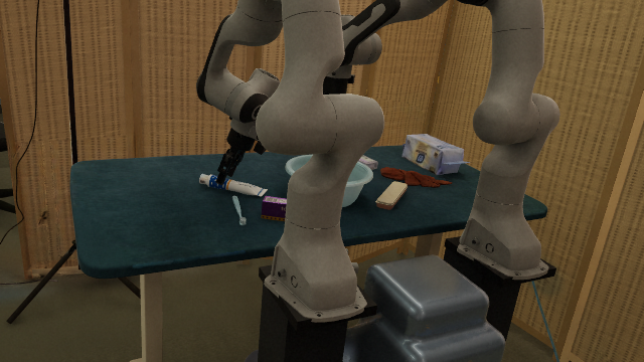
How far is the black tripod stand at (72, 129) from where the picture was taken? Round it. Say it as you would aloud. two hundred nine centimetres
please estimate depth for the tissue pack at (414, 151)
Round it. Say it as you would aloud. one hundred ninety-seven centimetres
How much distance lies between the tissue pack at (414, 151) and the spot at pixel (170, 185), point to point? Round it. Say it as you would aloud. ninety centimetres
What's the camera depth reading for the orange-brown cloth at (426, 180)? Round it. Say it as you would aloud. one hundred seventy-six centimetres
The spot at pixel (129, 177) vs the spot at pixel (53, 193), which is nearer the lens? the spot at pixel (129, 177)
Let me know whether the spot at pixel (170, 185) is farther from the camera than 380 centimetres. no
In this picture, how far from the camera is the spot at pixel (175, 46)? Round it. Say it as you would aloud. two hundred twenty-six centimetres
